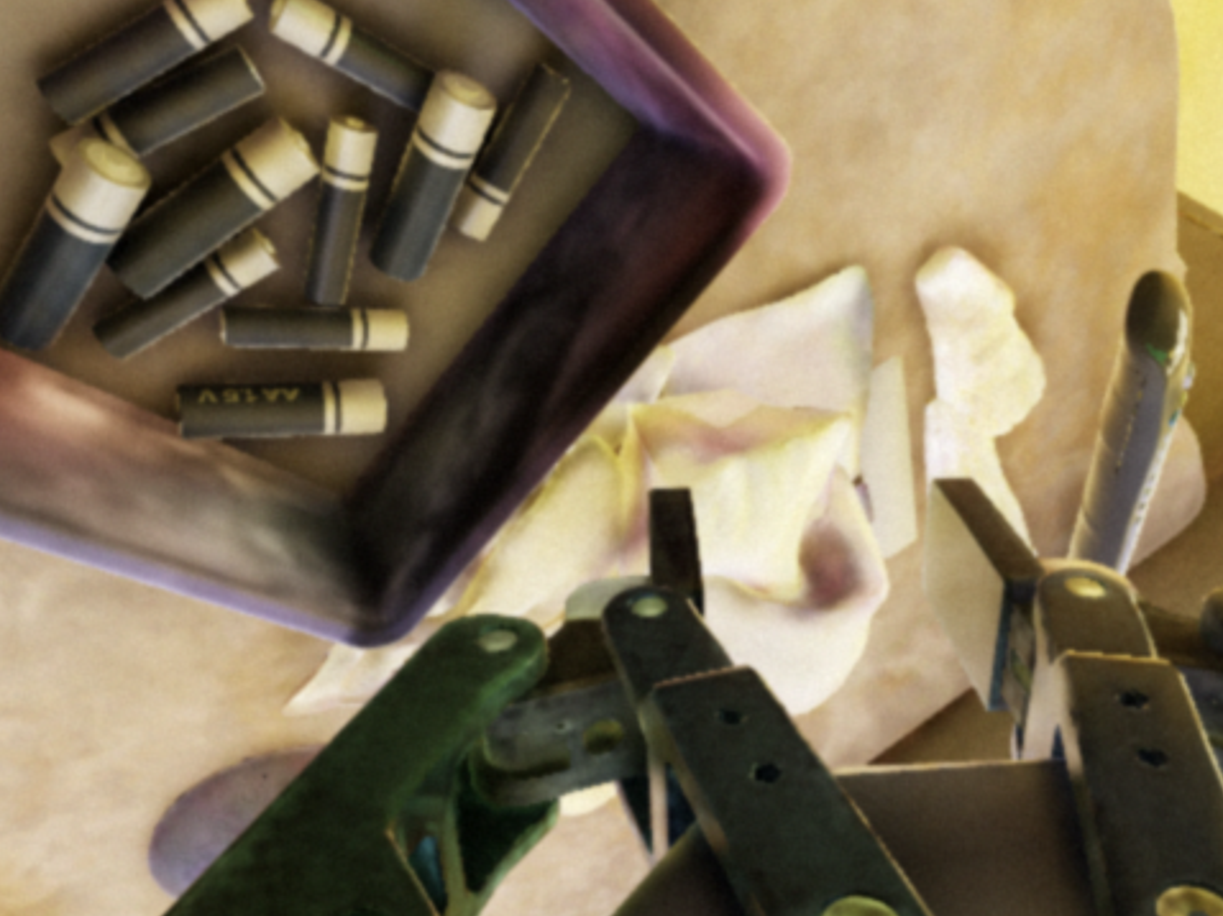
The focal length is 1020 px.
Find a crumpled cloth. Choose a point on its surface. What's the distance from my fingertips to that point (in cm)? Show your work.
Where the fingertips would meet: pixel (807, 530), depth ≈ 17.3 cm
Crumpled cloth: pixel (999, 377), depth ≈ 37.0 cm
Ahead = object depth - fingertip depth = 37.0 - 17.3 = 19.7 cm
Right of the fingertips ≈ 9.5 cm
Down from the fingertips ≈ -5.4 cm
Distance = √(ahead² + right² + down²) = √(19.7² + 9.5² + (-5.4)²) = 22.5 cm
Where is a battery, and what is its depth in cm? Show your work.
Location: (492, 190)
Edge pixels: (463, 232), (555, 71)
Apparent size = √((555 - 463)² + (232 - 71)²) = 185 px
True size ≈ 4.4 cm
Distance = focal length × true size / apparent size = 1020 × 4.4 / 185 = 24.3 cm
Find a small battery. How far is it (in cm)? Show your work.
Location: (154, 313)
Edge pixels: (102, 345), (271, 244)
Apparent size = √((271 - 102)² + (345 - 244)²) = 197 px
True size ≈ 4.5 cm
Distance = focal length × true size / apparent size = 1020 × 4.5 / 197 = 23.3 cm
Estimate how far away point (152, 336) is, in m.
0.236
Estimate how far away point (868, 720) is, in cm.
51.2
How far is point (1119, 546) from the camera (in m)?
0.405
